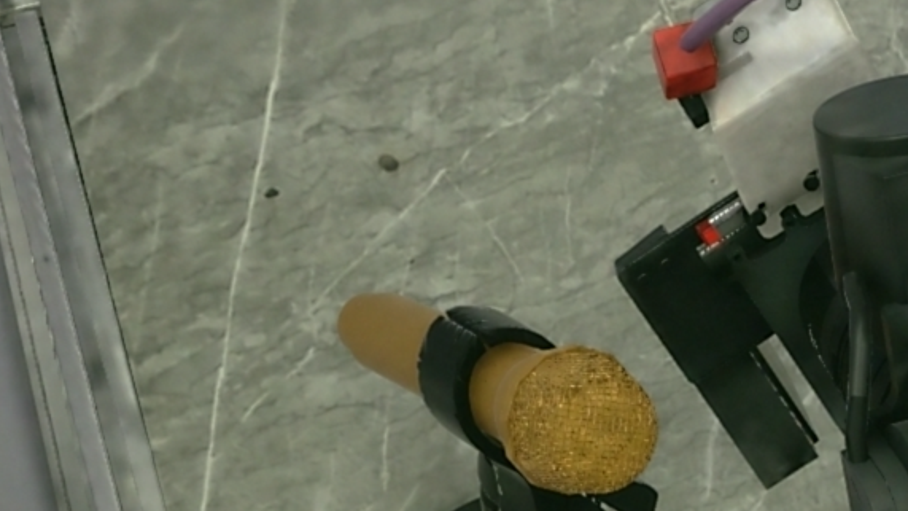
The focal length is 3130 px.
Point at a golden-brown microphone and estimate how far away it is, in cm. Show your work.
Position in the image: (551, 427)
Opposite edges: (561, 493), (565, 345)
Size in the image = √((565 − 561)² + (493 − 345)²) = 148 px
Actual size ≈ 4.9 cm
Distance from the camera = focal length × actual size / size in the image = 3130 × 4.9 / 148 = 103.6 cm
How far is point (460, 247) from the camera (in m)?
1.39
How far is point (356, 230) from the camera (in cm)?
139.8
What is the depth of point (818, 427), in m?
1.35
